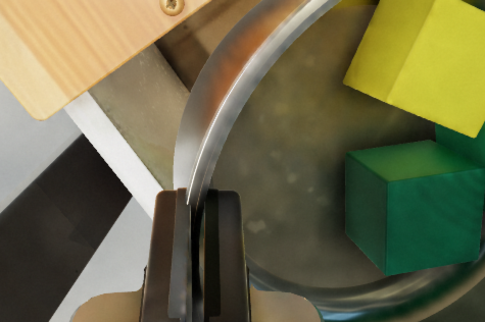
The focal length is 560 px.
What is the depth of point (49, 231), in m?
0.43
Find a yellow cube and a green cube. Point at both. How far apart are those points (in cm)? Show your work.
Yellow cube: pixel (417, 60), depth ~ 13.9 cm
Green cube: pixel (434, 194), depth ~ 15.3 cm
Gap in the image plane ~ 3.5 cm
Depth gap = 15.3 - 13.9 = 1.4 cm
Total distance = sqrt(gap in the image plane**2 + depth gap**2) = sqrt(3.5**2 + 1.4**2) = 3.8 cm
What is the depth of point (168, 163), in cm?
21.4
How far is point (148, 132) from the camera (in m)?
0.21
